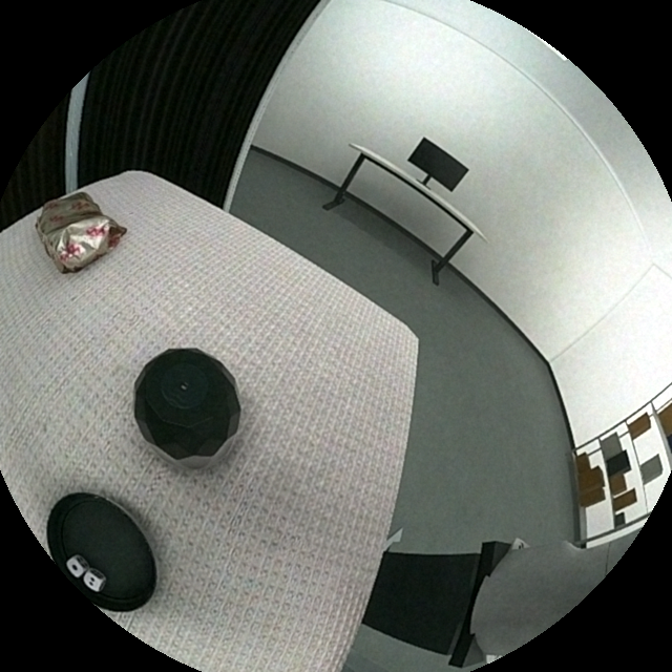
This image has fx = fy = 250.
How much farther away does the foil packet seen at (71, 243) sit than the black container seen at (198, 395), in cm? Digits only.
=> 2.3
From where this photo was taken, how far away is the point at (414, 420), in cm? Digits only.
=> 119.0
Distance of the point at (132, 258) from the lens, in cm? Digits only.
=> 20.6
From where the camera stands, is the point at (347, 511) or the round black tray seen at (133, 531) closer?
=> round black tray seen at (133, 531)
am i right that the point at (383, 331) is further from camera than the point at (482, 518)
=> no
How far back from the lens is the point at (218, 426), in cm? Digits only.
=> 11.6
